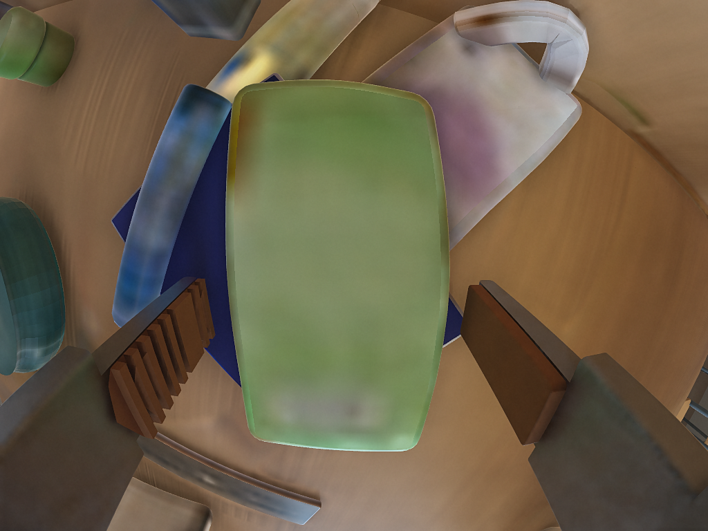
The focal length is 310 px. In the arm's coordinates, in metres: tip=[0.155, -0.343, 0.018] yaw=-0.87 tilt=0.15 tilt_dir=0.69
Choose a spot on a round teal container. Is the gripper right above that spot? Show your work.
Round teal container: at (16, 213)
Spot straight below the gripper: (336, 302)
Gap right in the picture ≈ -0.144 m
Gap up in the picture ≈ 0.029 m
Picture right, in the arm's axes = (cos(yaw), sin(yaw)) = (cos(-0.87), sin(-0.87)) = (0.645, -0.764)
Picture up, in the arm's axes = (-sin(yaw), cos(yaw)) = (0.764, 0.645)
Move = gap right * picture right + gap up * picture up = -0.144 * (0.645, -0.764) + 0.029 * (0.764, 0.645) = (-0.071, 0.129) m
Target = tip + move = (0.155, -0.343) + (-0.071, 0.129) = (0.084, -0.214) m
Distance to move = sqrt((-0.071)^2 + 0.129^2) = 0.147 m
Lined up (within 0.02 m)? 0.147 >= 0.02, so no
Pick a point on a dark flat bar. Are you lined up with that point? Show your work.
Dark flat bar: at (231, 491)
Spot straight below the gripper: (336, 302)
Gap right in the picture ≈ -0.057 m
Gap up in the picture ≈ -0.116 m
Picture right, in the arm's axes = (cos(yaw), sin(yaw)) = (cos(-0.87), sin(-0.87)) = (0.645, -0.764)
Picture up, in the arm's axes = (-sin(yaw), cos(yaw)) = (0.764, 0.645)
Move = gap right * picture right + gap up * picture up = -0.057 * (0.645, -0.764) + (-0.116) * (0.764, 0.645) = (-0.125, -0.031) m
Target = tip + move = (0.155, -0.343) + (-0.125, -0.031) = (0.030, -0.374) m
Distance to move = sqrt((-0.125)^2 + (-0.031)^2) = 0.129 m
Lined up (within 0.02 m)? 0.129 >= 0.02, so no
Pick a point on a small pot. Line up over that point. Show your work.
Small pot: at (66, 63)
Spot straight below the gripper: (336, 302)
Gap right in the picture ≈ -0.133 m
Gap up in the picture ≈ 0.100 m
Picture right, in the arm's axes = (cos(yaw), sin(yaw)) = (cos(-0.87), sin(-0.87)) = (0.645, -0.764)
Picture up, in the arm's axes = (-sin(yaw), cos(yaw)) = (0.764, 0.645)
Move = gap right * picture right + gap up * picture up = -0.133 * (0.645, -0.764) + 0.100 * (0.764, 0.645) = (-0.009, 0.166) m
Target = tip + move = (0.155, -0.343) + (-0.009, 0.166) = (0.146, -0.177) m
Distance to move = sqrt((-0.009)^2 + 0.166^2) = 0.166 m
Lined up already (within 0.02 m)? 0.166 >= 0.02, so no
